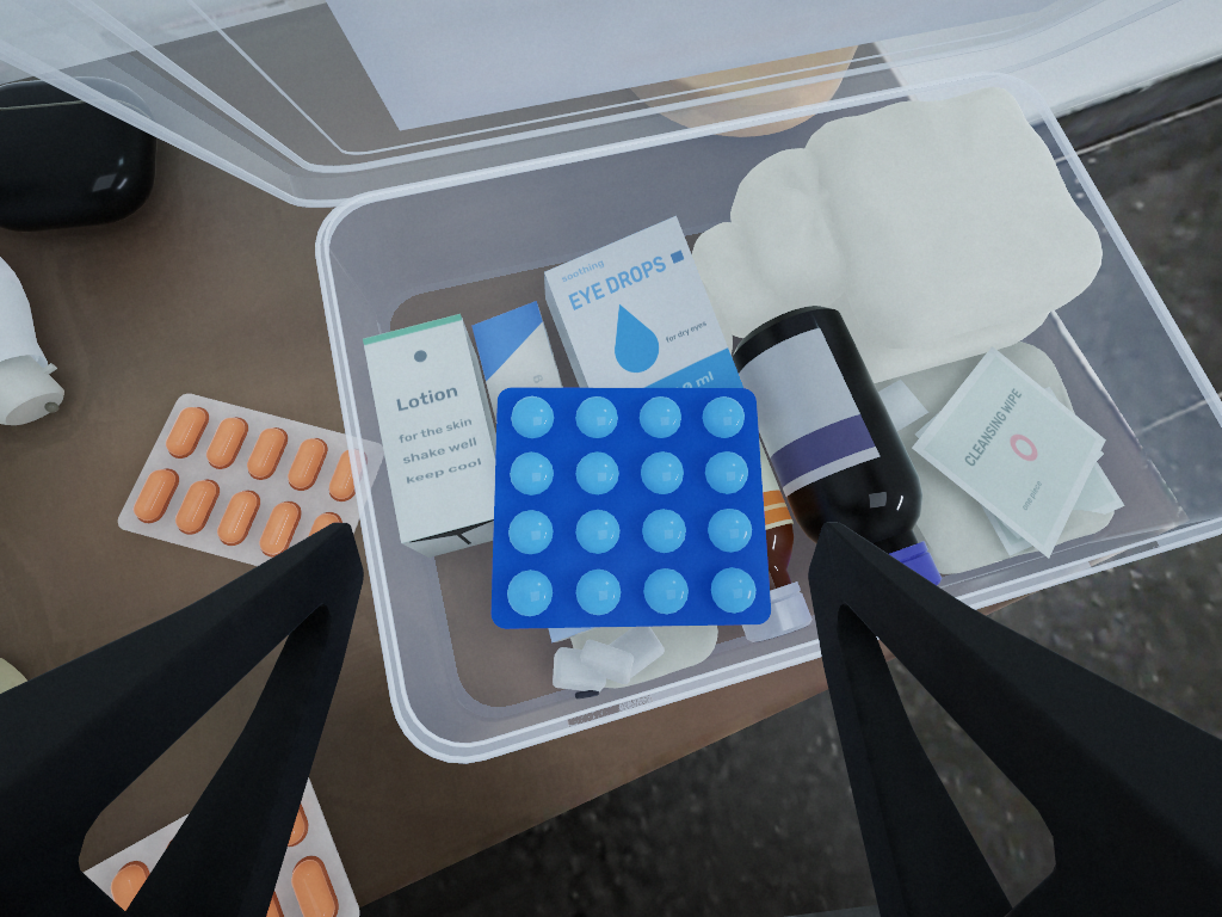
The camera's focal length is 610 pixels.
Q1. What's the blue pill strip located at (686, 467)'s width, in centimetres? Round it. Digits only.
A1. 7

Q2. Please tell me the depth of the blue pill strip located at (686, 467) as seen from the camera. In centimetres, please. Round it. Digits only.
A2. 17

Q3. How far is the small white blocks located at (625, 659) to the blue pill strip located at (686, 467), in centimetres? Round it. Digits only.
A3. 5

